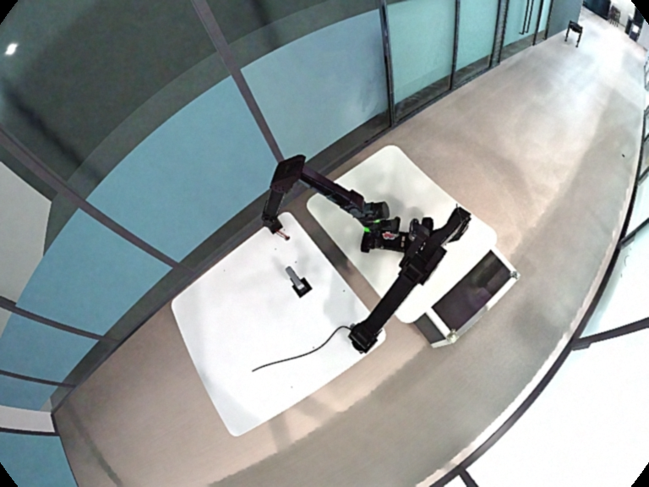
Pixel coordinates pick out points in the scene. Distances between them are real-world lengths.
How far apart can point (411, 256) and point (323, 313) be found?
42.8 centimetres

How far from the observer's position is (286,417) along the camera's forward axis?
1.46 metres

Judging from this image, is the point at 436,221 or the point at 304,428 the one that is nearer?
the point at 436,221

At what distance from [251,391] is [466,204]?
6.022ft

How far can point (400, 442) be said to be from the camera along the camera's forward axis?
1.25 meters

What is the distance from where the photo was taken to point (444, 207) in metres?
1.09

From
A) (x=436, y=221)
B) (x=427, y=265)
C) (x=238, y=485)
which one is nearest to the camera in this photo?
(x=427, y=265)

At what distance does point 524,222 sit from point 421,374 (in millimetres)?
1336

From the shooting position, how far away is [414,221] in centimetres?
87.1

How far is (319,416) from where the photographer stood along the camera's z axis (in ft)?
4.67

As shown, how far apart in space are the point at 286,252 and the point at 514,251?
1.57m

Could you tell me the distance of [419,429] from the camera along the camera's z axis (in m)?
1.26

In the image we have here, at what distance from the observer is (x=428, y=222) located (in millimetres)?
916

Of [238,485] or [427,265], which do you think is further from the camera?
[238,485]

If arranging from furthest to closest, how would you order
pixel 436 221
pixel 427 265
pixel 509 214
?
pixel 509 214
pixel 436 221
pixel 427 265

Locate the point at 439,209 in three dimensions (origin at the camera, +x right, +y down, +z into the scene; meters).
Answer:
(0.500, -0.148, 1.091)

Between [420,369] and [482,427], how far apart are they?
57.7 cm

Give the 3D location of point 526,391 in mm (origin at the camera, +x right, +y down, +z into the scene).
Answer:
(1263, 924, 1177)

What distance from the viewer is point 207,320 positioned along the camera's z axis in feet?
3.40

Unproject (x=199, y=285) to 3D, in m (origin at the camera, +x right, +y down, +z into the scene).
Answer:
(-0.567, 0.189, 1.120)

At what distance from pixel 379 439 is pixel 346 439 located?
0.20 m

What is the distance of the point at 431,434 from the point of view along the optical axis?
48.48 inches
